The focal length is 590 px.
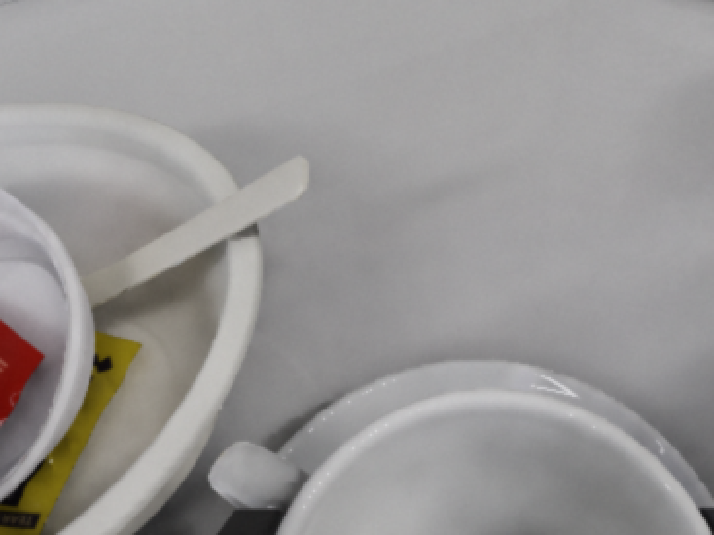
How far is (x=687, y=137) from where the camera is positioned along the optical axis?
231 mm

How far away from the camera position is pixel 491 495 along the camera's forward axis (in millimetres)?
107

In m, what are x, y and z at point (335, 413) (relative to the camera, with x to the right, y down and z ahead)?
(-0.005, 0.039, 0.155)

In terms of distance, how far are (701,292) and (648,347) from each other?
1.20 inches

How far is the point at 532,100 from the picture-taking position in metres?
0.26

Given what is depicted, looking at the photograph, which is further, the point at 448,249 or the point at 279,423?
the point at 448,249

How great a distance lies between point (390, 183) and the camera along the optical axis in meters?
0.24

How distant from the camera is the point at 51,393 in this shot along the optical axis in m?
0.17

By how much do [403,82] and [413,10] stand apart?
0.06 m

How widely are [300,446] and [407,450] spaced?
0.201ft

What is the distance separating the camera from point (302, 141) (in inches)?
10.22

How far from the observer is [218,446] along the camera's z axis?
17.6 cm

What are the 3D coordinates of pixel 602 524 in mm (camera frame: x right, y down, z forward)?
(43, 45, 93)

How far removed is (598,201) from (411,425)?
15.9 centimetres

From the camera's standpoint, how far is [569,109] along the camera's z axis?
0.25 meters
